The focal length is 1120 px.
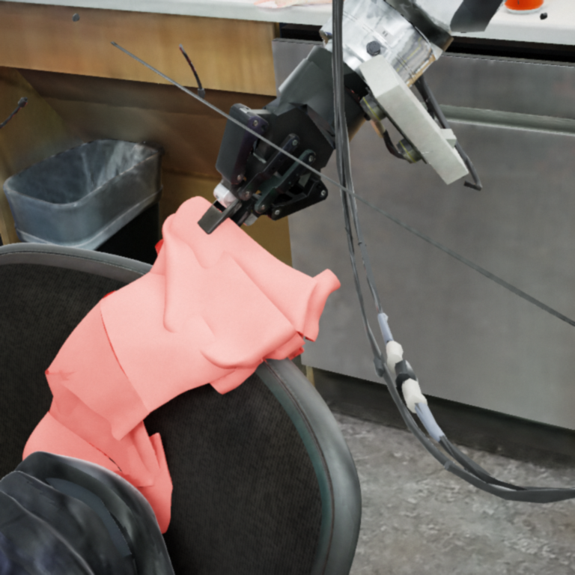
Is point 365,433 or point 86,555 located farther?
point 365,433

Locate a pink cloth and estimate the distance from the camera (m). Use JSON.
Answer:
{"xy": [130, 372], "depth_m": 0.889}

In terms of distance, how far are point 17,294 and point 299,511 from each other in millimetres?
391

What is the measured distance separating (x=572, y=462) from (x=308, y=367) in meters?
0.602

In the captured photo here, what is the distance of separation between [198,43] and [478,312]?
2.403ft

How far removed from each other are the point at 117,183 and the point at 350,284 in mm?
727

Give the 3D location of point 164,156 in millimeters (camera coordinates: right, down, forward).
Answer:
(-312, -331, 2845)

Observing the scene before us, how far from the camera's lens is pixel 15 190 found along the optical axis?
2.657 metres

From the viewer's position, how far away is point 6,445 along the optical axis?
108.9 cm

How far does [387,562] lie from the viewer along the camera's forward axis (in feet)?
6.529

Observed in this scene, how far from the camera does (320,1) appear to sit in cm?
195.9

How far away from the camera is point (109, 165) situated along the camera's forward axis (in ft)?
9.401

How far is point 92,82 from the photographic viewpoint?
2.595 m

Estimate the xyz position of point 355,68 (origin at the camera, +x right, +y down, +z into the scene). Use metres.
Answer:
(0.054, -0.174, 0.894)

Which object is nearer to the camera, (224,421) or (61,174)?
(224,421)

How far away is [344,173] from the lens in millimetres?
728

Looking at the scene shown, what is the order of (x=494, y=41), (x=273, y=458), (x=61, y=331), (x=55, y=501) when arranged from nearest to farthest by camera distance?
(x=273, y=458), (x=55, y=501), (x=61, y=331), (x=494, y=41)

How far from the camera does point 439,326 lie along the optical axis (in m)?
2.127
